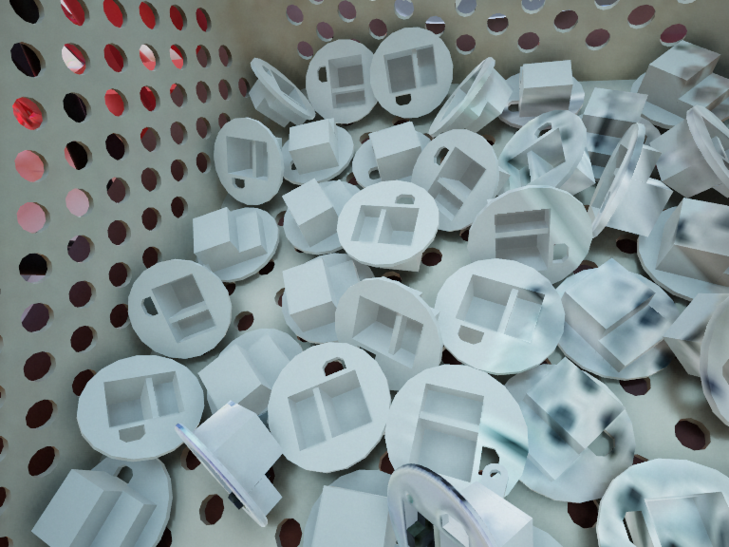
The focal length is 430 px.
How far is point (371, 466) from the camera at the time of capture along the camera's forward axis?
0.12 metres

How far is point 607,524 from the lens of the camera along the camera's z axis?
0.284 feet

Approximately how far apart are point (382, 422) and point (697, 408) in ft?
0.26

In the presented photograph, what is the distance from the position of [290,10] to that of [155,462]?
0.826 ft

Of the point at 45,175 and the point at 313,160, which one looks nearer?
the point at 45,175

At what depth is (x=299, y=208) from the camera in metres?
0.15

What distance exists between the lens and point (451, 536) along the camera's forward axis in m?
0.08

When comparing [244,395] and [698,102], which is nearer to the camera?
[244,395]

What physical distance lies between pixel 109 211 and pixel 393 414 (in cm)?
10.7

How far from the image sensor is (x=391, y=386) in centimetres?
12.2

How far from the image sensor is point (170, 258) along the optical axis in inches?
6.23

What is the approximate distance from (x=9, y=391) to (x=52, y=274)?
32mm

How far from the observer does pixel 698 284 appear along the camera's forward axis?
11.8 cm

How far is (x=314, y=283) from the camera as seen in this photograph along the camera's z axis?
131mm

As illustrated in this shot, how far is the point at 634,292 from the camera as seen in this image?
10.8 cm

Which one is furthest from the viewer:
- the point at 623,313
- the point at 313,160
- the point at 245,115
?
the point at 245,115

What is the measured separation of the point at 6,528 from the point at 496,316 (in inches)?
5.72

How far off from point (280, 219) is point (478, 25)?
0.357 ft

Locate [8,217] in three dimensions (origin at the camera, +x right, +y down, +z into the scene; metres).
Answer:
(-0.091, -0.014, 0.109)

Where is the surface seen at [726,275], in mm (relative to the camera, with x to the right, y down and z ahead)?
(96, 1, 113)

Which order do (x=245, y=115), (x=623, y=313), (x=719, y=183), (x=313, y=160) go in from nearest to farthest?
(x=623, y=313), (x=719, y=183), (x=313, y=160), (x=245, y=115)

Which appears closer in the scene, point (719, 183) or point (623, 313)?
point (623, 313)

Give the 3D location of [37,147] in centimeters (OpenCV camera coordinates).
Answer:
(-8.8, -3.4, 11.5)
